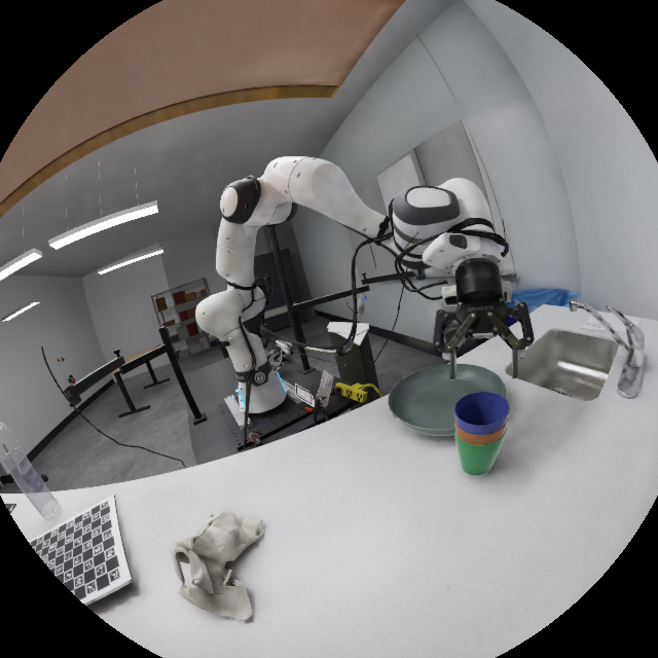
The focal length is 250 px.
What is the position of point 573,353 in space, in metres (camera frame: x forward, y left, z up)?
(0.570, -0.820, -0.081)

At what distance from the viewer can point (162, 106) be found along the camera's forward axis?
11.4 centimetres

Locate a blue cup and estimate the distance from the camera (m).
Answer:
(472, 406), 0.320 m

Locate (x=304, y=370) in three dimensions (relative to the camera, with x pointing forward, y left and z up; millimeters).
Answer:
(1091, 105, -181)

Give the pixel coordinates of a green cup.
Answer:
(473, 454)

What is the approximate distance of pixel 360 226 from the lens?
1.634ft

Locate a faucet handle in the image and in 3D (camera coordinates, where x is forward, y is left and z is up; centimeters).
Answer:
[611, 308], at (30.9, -62.7, 4.5)

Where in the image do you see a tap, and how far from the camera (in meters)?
(574, 302), 0.408 meters

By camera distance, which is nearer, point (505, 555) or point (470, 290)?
point (505, 555)

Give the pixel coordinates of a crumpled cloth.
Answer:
(226,528)

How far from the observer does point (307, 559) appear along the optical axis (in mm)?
230

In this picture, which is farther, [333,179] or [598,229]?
[598,229]

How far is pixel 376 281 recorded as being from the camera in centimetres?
103.0

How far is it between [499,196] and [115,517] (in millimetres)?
2313

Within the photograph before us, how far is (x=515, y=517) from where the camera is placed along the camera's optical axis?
194mm

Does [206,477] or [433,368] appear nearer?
[206,477]

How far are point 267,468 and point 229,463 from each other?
0.10m

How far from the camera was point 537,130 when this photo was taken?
2.648 ft

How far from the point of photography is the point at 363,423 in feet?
1.68

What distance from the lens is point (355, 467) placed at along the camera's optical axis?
1.279ft

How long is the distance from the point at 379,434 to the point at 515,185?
1.75 metres

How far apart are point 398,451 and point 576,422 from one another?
34.2 cm
